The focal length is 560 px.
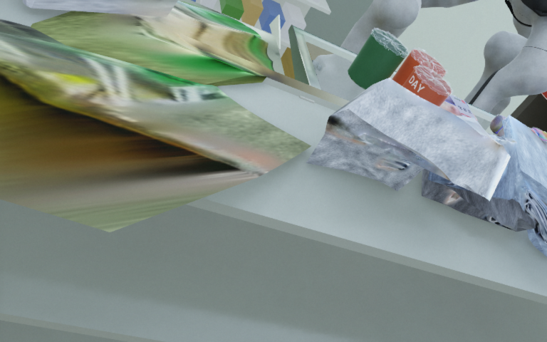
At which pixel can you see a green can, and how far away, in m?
(367, 68), 1.012 m

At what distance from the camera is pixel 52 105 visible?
51.0 centimetres

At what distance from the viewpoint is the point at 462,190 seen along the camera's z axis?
82.9 cm

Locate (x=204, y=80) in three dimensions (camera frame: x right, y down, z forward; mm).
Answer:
(-95, -124, 765)

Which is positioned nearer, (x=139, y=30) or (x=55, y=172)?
(x=55, y=172)

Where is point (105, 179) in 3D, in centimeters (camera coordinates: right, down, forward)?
(-14.7, 0.7, 48.5)

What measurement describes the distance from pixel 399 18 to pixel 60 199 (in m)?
1.057

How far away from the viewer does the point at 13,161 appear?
0.454m

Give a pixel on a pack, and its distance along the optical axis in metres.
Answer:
[73,157], 0.483 metres

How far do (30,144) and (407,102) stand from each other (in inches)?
18.52

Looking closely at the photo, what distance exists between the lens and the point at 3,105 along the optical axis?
0.482 m

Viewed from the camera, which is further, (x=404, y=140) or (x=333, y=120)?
(x=333, y=120)

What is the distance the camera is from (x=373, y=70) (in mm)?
1009

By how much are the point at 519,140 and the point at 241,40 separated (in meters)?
0.486

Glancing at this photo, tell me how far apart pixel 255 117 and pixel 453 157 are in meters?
0.266

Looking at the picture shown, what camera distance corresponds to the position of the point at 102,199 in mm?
471

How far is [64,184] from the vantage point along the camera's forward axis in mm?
463

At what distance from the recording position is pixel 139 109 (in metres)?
0.603

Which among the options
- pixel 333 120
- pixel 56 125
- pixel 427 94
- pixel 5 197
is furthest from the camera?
pixel 427 94
